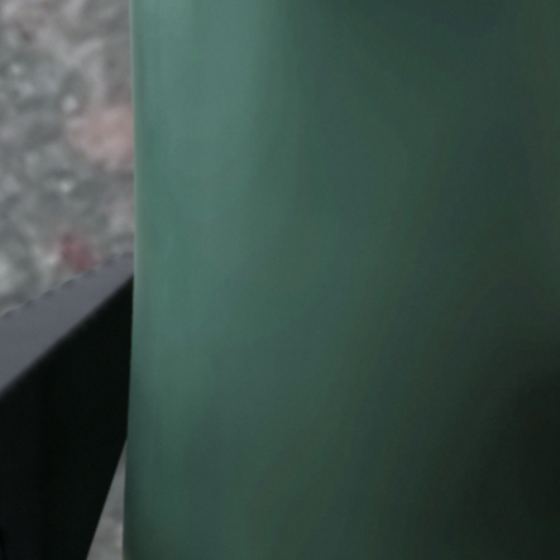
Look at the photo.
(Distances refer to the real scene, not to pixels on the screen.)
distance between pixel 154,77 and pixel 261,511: 4 centimetres
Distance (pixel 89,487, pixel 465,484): 4 centimetres
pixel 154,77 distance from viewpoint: 6 centimetres
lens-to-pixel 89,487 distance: 9 centimetres
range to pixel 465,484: 6 centimetres
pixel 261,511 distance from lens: 7 centimetres
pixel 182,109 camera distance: 6 centimetres
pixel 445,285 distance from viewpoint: 6 centimetres
